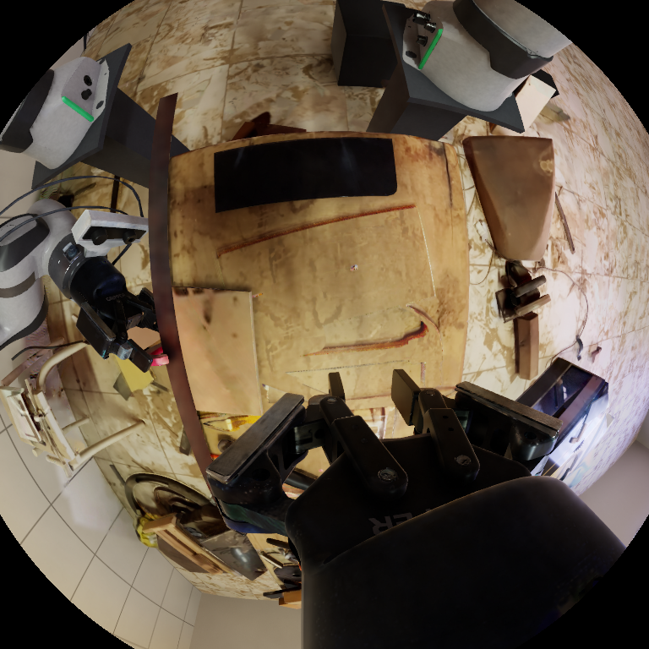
The camera is separated from the wooden board at pixel 210,335 by 25.9 centimeters.
Relative to the camera, the long metal ruler at pixel 159,192 sits at a depth of 21.7 centimeters.
From the lens, the point at 364,214 is about 25.0 centimeters away.
